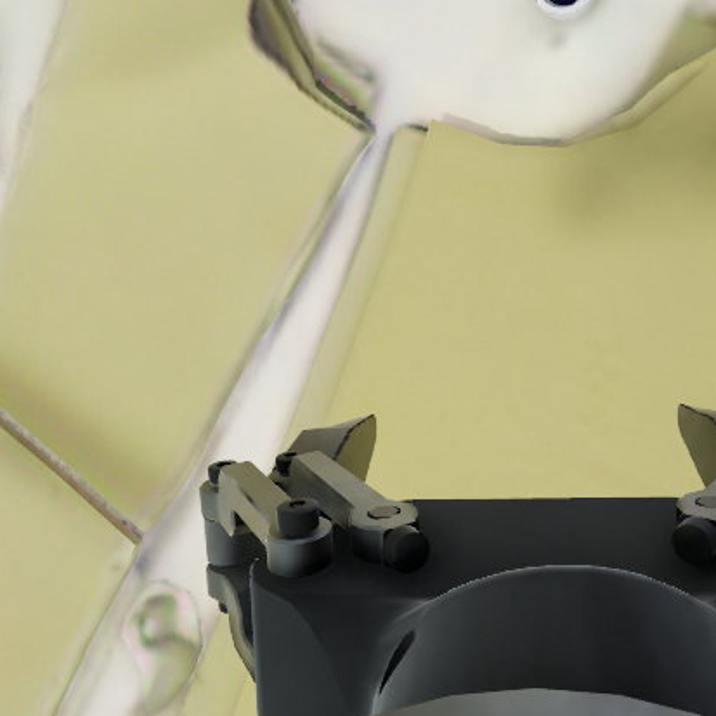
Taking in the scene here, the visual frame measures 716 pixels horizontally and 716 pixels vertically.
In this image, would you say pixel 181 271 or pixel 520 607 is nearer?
pixel 520 607

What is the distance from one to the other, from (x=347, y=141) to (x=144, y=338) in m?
0.165

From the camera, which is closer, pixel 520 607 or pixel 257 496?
pixel 520 607

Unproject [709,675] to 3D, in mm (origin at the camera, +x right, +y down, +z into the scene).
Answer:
(35, 32, 80)

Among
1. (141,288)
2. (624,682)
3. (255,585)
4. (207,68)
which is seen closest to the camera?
(624,682)

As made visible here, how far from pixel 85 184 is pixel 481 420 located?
0.267 meters

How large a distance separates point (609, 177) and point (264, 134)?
0.601 feet

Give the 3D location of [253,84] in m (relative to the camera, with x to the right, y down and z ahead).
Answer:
(-0.054, -0.145, 0.420)

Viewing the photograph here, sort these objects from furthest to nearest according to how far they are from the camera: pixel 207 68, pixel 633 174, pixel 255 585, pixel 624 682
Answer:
1. pixel 207 68
2. pixel 633 174
3. pixel 255 585
4. pixel 624 682

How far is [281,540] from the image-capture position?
4.95 inches

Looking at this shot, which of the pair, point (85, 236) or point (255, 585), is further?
point (85, 236)

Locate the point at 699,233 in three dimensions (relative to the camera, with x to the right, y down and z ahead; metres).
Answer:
(0.149, -0.054, 0.331)

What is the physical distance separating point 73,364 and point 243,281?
126mm

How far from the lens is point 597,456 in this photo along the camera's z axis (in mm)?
365

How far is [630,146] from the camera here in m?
0.339

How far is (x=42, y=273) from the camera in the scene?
502 mm

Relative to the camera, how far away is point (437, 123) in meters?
0.380

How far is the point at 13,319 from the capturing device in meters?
0.516

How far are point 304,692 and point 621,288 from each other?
27.3cm

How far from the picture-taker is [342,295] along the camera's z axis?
42.1 centimetres

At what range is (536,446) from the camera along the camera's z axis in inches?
14.89

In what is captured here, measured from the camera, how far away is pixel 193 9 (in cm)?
43.3

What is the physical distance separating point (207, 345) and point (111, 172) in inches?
4.53
